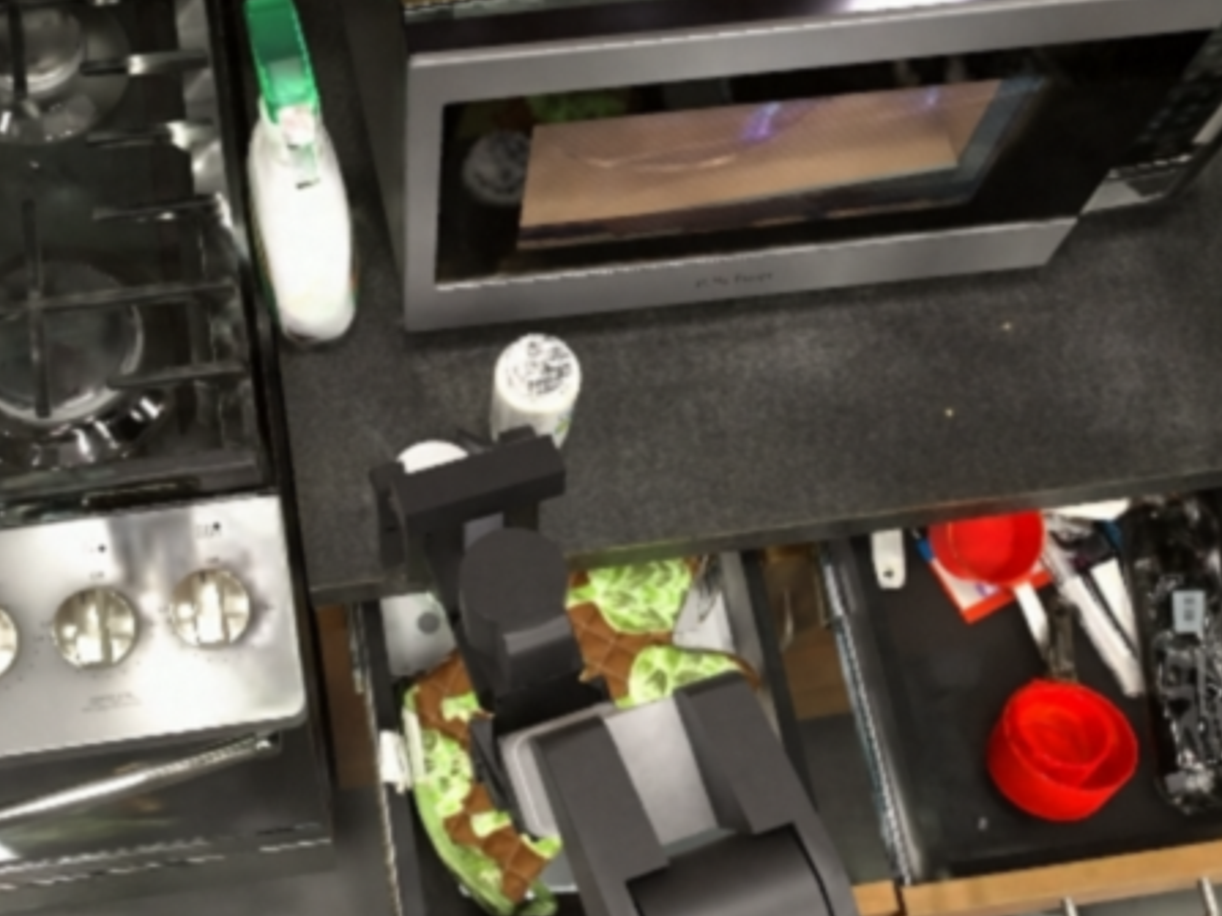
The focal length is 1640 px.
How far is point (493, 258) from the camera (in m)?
1.025
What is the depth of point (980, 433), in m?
1.102
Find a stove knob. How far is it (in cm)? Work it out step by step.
Pixel: (83, 635)
Opposite edges: (52, 628), (141, 628)
Apparent size = 141 - 52 = 89 px
Real size ≈ 5.2 cm
Distance = focal length * real size / apparent size = 1640 * 5.2 / 89 = 95.8 cm
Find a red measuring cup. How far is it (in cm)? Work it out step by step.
Pixel: (999, 753)
Opposite edges: (1008, 698), (1108, 798)
Apparent size = sqrt((1108 - 1008)^2 + (798 - 698)^2) = 141 px
Real size ≈ 9.0 cm
Distance = focal length * real size / apparent size = 1640 * 9.0 / 141 = 104.7 cm
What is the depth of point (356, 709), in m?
1.461
